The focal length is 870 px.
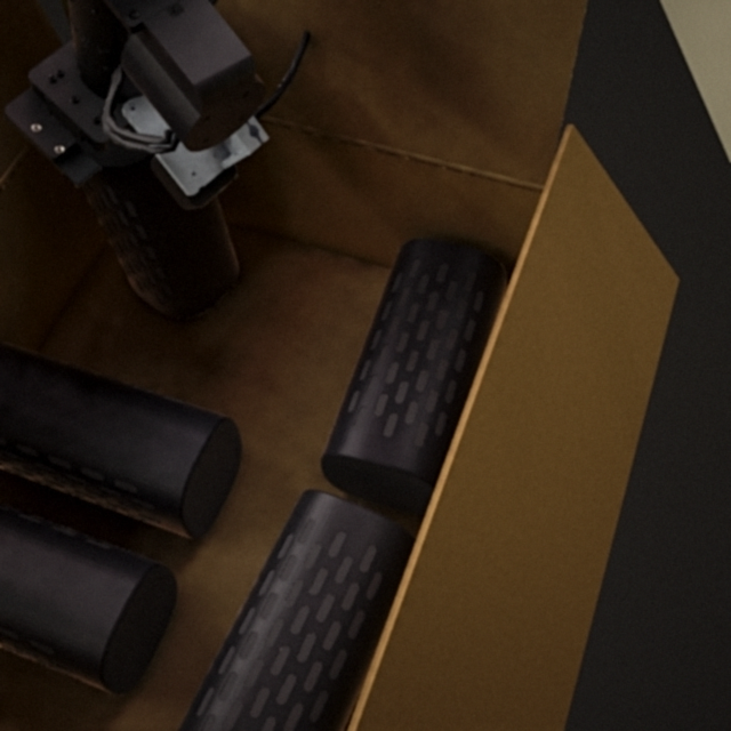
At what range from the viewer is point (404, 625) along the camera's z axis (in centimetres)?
43.1

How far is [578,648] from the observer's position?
536 mm

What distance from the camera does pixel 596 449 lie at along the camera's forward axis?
1.861ft

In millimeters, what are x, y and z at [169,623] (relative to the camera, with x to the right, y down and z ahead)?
(-149, 196, 658)

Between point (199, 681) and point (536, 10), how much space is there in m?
0.514

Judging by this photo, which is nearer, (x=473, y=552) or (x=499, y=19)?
(x=473, y=552)

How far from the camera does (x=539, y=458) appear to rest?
0.521m

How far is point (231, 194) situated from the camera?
801 millimetres

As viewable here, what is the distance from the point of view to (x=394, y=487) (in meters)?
0.649

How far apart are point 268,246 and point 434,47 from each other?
300mm

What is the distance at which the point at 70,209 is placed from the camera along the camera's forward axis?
76.6cm

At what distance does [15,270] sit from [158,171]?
0.718 feet

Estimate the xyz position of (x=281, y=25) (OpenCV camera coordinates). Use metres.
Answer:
(-0.059, -0.239, 0.609)

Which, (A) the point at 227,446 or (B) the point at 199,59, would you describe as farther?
(A) the point at 227,446

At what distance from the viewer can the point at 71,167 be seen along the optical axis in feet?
1.858

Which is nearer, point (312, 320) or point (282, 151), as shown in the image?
point (282, 151)

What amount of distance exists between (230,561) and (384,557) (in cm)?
15.1
